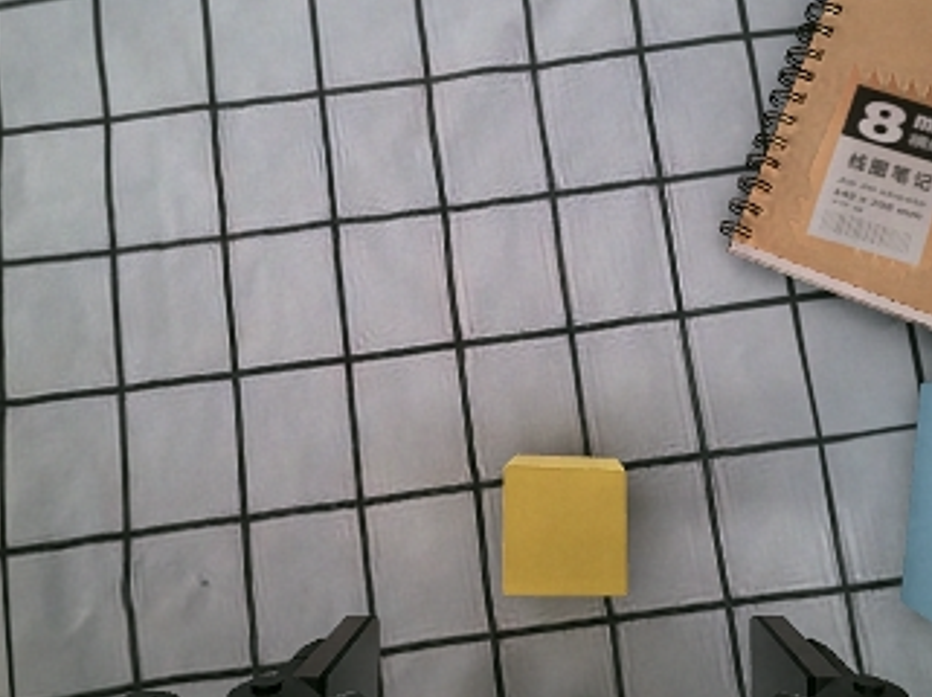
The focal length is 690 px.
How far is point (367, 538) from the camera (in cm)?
22.7
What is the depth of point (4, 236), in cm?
23.9
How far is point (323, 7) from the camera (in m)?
0.251
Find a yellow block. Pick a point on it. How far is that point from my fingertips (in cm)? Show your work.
Where the fingertips would meet: pixel (564, 650), depth ≈ 16.5 cm
Yellow block: pixel (576, 541), depth ≈ 19.2 cm
Ahead = object depth - fingertip depth = 19.2 - 16.5 = 2.7 cm
Right of the fingertips ≈ 0.4 cm
Down from the fingertips ≈ -1.6 cm
Total distance = √(ahead² + right² + down²) = √(2.7² + 0.4² + (-1.6)²) = 3.2 cm
